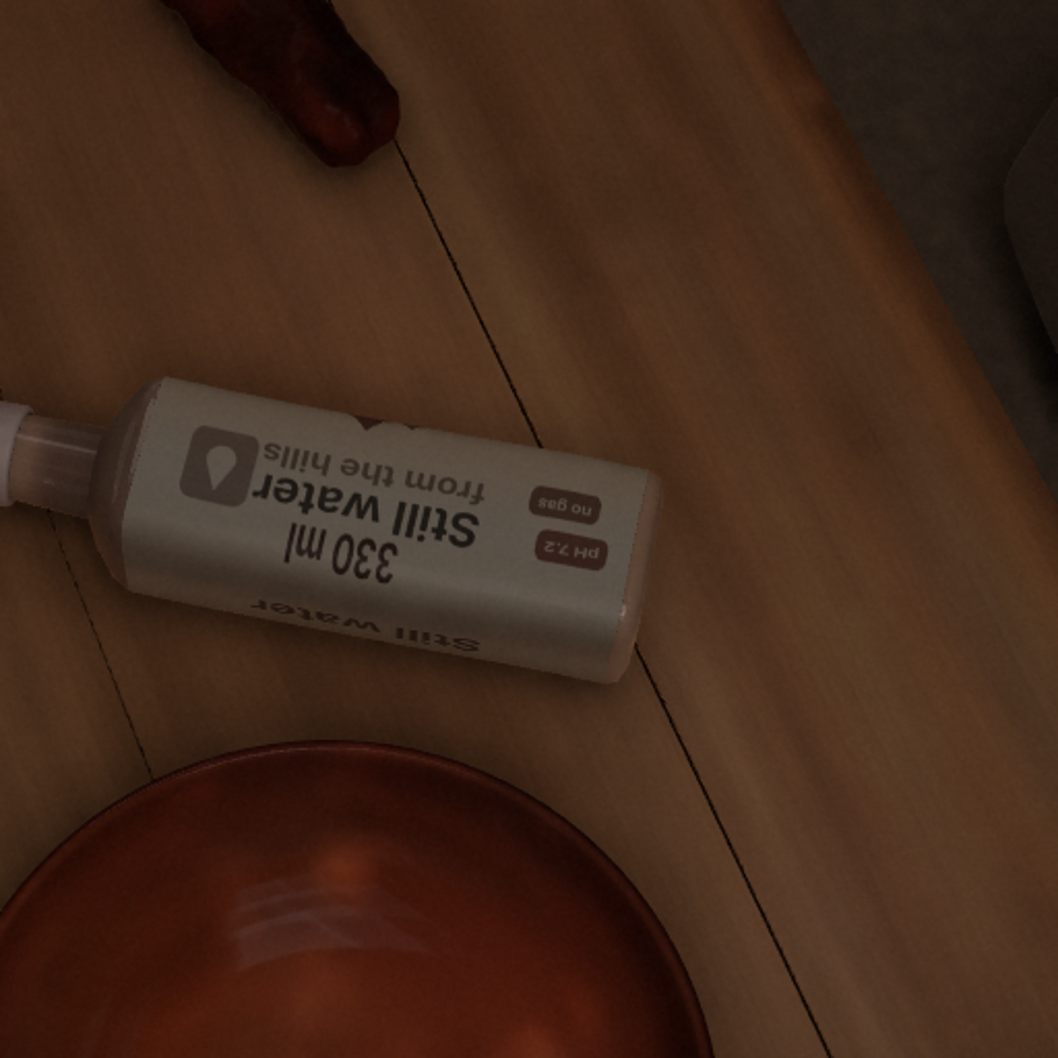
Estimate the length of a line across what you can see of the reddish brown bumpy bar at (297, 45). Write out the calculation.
True span ≈ 3.9 cm
Edge pixels: (253, 92), (333, 8)
Apparent span = √((333 − 253)² + (92 − 8)²) = 116 px
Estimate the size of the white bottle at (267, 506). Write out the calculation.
True span ≈ 19.3 cm
Edge pixels: (12, 458), (648, 580)
Apparent span = √((648 − 12)² + (580 − 458)²) = 648 px
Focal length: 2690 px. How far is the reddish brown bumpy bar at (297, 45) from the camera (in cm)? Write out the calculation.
Depth = focal length × true span / apparent span = 2690 × 3.9 / 116 = 90.4 cm
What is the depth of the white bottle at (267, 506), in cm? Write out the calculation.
Depth = focal length × true span / apparent span = 2690 × 19.3 / 648 = 80.1 cm
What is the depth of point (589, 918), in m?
0.75
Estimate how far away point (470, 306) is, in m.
0.88
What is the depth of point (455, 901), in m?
0.77
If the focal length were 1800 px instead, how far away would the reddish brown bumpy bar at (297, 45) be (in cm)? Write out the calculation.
Depth = focal length × true span / apparent span = 1800 × 3.9 / 116 = 60.5 cm
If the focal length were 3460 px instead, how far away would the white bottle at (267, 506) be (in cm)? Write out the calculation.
Depth = focal length × true span / apparent span = 3460 × 19.3 / 648 = 103.1 cm
